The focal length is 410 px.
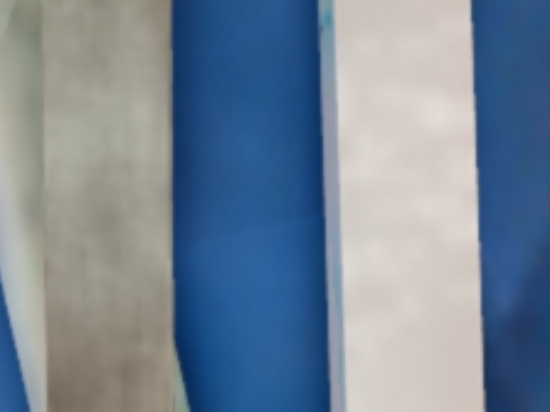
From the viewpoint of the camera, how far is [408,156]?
154mm

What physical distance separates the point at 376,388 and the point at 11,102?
0.487ft

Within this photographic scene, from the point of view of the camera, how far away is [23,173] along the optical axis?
119 mm

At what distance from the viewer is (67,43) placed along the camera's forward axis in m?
0.117

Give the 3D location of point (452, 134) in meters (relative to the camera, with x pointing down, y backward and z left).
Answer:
(-0.020, -0.160, -0.051)

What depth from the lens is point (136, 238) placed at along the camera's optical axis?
114 mm

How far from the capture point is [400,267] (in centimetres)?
14.7

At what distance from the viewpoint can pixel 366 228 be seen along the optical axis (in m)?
0.145

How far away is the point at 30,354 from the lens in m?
0.111

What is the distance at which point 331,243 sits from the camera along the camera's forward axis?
0.147m

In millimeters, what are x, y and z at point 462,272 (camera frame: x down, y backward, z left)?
(24, -154, -55)

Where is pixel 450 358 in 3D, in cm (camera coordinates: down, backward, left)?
(5.1, -14.8, -5.2)

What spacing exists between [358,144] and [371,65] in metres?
0.026

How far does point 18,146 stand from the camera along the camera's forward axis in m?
0.120

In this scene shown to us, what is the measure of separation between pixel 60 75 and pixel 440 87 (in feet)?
0.393
